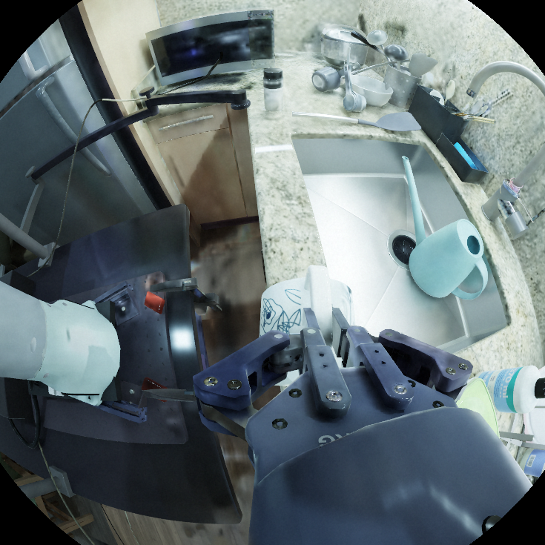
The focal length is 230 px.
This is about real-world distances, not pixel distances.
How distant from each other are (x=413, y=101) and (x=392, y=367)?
2.606ft

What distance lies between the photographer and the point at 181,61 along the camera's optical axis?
1.852 ft

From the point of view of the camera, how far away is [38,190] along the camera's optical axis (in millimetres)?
386

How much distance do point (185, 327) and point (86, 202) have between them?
0.719m

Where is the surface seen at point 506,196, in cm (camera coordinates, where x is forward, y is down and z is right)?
(29.3, -16.6, 50.5)

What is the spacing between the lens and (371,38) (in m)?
0.387

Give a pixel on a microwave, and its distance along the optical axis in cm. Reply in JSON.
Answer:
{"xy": [187, 56], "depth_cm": 55.0}

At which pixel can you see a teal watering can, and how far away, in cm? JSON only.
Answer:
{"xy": [440, 260], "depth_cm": 38.3}

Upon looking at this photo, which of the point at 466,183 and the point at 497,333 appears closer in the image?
the point at 497,333

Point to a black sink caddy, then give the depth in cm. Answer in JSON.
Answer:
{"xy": [433, 114], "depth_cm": 42.2}

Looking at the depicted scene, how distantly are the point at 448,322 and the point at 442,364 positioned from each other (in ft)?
1.652

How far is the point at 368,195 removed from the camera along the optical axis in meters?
0.580

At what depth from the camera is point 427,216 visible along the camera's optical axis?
546mm

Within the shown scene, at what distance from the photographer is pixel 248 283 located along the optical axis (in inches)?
49.40

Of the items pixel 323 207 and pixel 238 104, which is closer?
pixel 238 104

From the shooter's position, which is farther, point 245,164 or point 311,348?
point 245,164

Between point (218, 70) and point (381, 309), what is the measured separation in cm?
99.2

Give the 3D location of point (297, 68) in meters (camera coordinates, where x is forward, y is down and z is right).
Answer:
(0.666, -0.820, 0.098)

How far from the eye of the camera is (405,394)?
0.206ft

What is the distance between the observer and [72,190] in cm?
56.4

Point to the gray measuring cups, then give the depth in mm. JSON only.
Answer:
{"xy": [328, 76], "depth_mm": 498}
